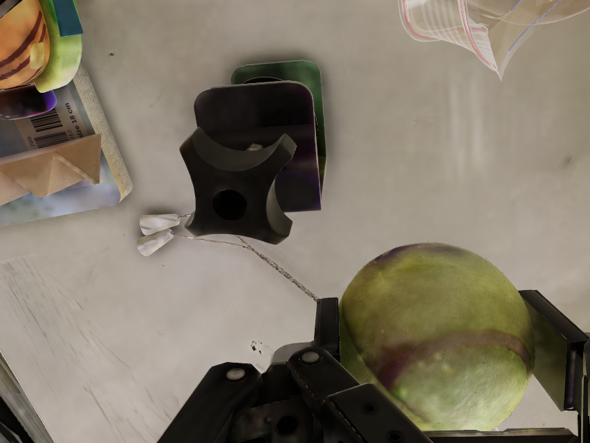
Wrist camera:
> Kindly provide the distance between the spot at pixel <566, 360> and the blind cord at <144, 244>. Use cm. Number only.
22.7
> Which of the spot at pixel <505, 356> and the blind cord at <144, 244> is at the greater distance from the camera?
blind cord at <144, 244>
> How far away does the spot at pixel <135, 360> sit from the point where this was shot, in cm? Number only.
33.6
